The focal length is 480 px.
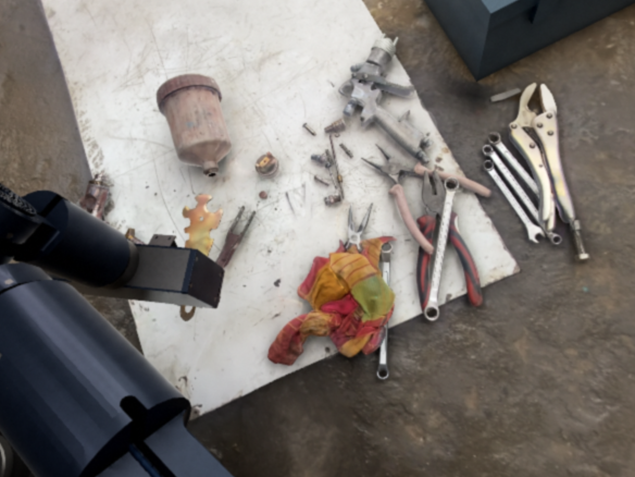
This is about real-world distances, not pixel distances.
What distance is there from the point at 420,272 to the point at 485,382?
0.160 m

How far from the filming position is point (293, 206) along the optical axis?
0.717 m

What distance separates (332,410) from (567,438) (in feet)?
0.941

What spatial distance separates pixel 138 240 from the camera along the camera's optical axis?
73.2cm

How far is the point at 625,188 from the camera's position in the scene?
2.083 feet

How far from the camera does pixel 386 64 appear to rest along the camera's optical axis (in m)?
0.725

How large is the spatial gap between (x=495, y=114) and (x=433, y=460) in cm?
47.8

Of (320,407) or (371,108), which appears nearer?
(320,407)

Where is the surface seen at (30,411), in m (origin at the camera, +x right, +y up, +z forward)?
(-0.133, -0.080, 0.224)

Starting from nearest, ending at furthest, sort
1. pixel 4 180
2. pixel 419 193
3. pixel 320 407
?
pixel 320 407 < pixel 419 193 < pixel 4 180

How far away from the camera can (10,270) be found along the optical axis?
275 millimetres

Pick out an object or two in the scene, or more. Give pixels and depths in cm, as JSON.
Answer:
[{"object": "gold flat wrench", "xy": [200, 229], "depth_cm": 62.1}, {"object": "silver locking pliers", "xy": [555, 192], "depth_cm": 63.5}, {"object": "pink handled pliers", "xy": [398, 168], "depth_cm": 68.8}, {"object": "silver spray gun", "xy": [377, 62], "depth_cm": 71.3}, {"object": "spray gun paint cup", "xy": [211, 136], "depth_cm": 68.8}]

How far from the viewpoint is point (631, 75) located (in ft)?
2.199

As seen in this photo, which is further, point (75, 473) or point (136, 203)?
point (136, 203)

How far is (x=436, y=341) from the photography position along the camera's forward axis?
2.082 feet

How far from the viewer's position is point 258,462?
641 millimetres

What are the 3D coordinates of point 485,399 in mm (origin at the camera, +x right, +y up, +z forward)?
(212, -202, 607)

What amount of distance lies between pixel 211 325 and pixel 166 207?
0.203 m
